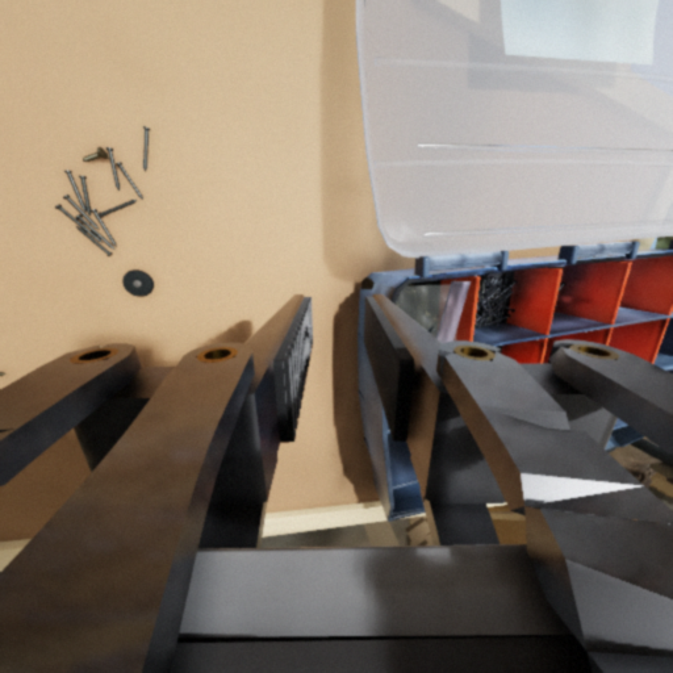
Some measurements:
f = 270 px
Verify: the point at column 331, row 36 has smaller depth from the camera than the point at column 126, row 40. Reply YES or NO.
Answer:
NO.
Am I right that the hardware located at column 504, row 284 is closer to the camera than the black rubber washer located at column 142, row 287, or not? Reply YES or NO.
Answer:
NO.
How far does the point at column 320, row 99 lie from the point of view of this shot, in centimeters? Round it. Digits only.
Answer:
16
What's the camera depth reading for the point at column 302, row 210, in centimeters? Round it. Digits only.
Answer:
17
